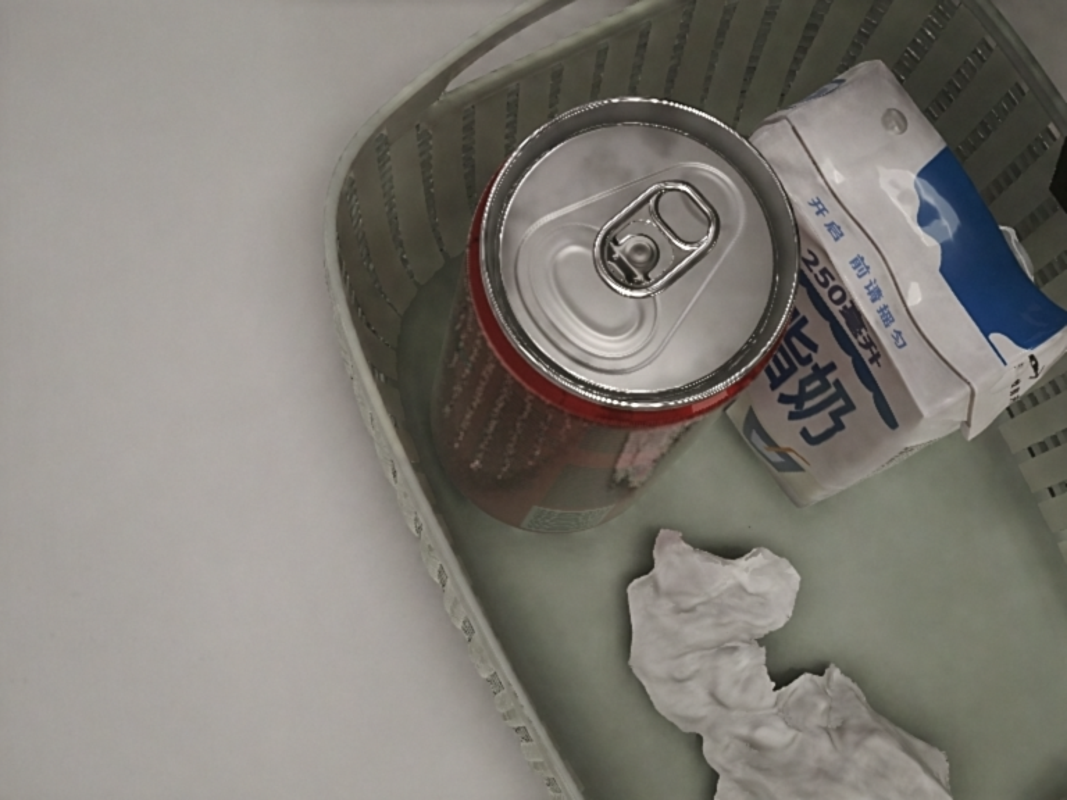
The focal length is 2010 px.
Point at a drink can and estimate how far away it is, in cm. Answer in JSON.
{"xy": [606, 318], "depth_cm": 33.1}
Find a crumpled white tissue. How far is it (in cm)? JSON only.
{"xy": [689, 614], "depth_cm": 44.8}
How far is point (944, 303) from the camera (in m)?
0.38
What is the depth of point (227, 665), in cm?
45.8
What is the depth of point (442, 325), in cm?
47.7
